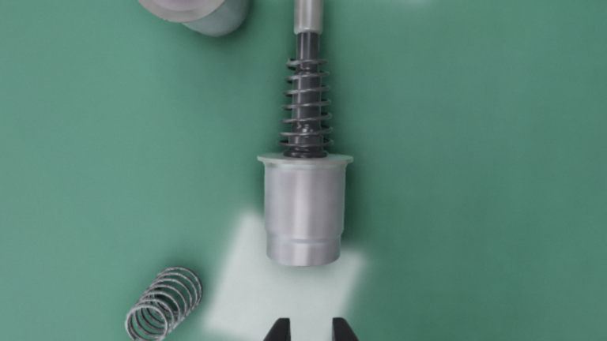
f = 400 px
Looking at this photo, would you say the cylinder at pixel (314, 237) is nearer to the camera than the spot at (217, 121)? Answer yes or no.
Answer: Yes
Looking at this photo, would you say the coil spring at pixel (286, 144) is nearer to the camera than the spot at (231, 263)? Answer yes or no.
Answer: Yes
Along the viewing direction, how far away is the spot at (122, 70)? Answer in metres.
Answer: 0.141 metres
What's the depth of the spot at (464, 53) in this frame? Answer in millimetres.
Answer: 133 millimetres
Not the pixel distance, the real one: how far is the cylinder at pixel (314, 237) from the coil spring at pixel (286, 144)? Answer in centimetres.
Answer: 2.9 centimetres
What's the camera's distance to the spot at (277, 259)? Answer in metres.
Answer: 0.122 metres
